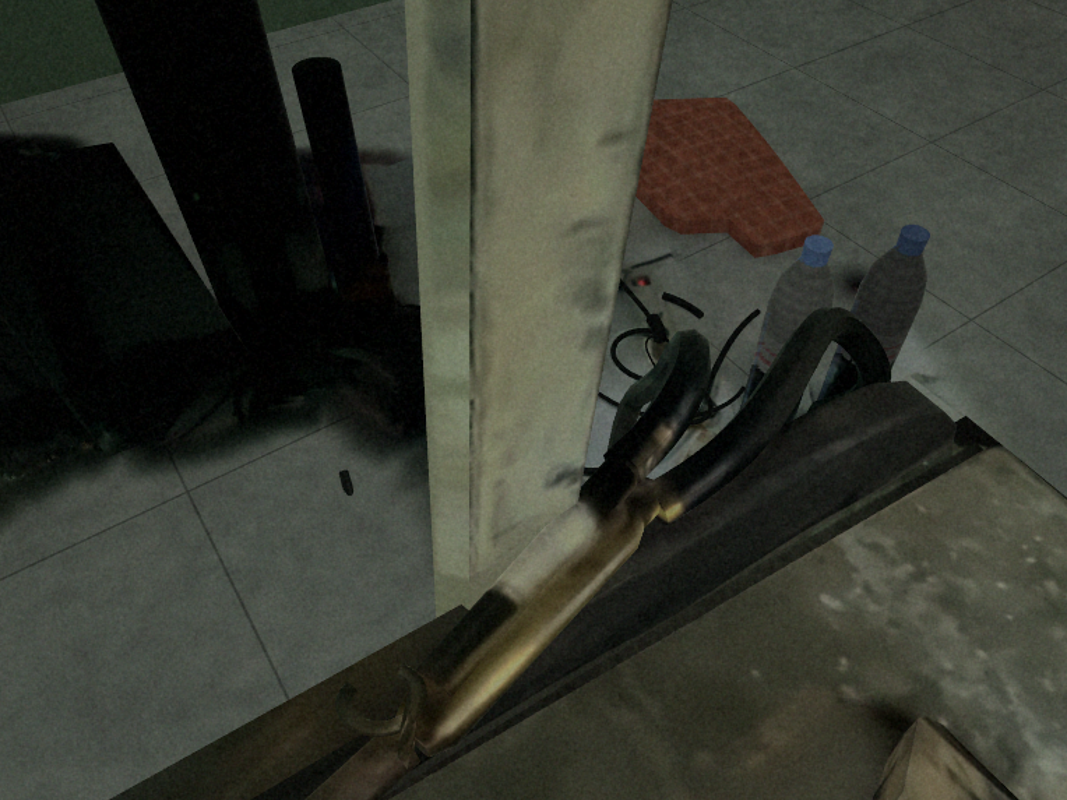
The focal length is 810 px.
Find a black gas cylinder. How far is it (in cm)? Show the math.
Position in the image: (228, 95)
Opposite edges: (145, 124), (275, 71)
Span in the image = √((275 - 145)² + (124 - 71)²) = 140 px
Real span ≈ 17.8 cm
Depth = focal length · real span / span in the image = 810 · 17.8 / 140 = 103.0 cm
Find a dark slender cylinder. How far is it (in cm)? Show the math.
Position in the image: (369, 282)
Opposite edges: (310, 57), (375, 324)
Span in the image = √((375 - 310)² + (324 - 57)²) = 275 px
Real span ≈ 42.8 cm
Depth = focal length · real span / span in the image = 810 · 42.8 / 275 = 126.1 cm
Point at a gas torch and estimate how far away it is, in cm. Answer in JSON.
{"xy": [472, 661], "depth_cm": 18.1}
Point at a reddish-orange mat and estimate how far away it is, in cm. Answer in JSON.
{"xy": [766, 204], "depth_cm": 152.9}
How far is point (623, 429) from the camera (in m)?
0.49
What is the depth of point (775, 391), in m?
0.24
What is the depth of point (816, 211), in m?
1.52
